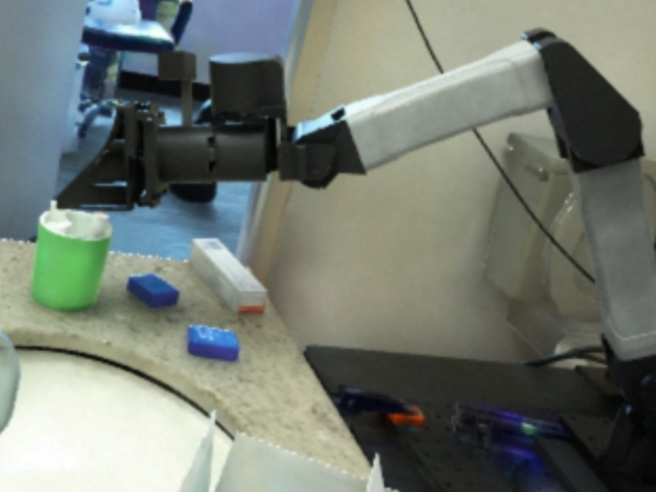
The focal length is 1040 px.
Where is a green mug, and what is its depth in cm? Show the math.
Location: (62, 288)
Opposite edges: (36, 253), (103, 270)
Apparent size = sqrt((103 - 36)**2 + (270 - 253)**2) = 69 px
Real size ~ 7.0 cm
Distance = focal length * real size / apparent size = 1040 * 7.0 / 69 = 105.5 cm
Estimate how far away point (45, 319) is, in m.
1.044
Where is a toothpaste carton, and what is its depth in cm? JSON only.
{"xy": [211, 265], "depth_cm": 121.2}
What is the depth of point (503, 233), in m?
2.754
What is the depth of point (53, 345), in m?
1.030
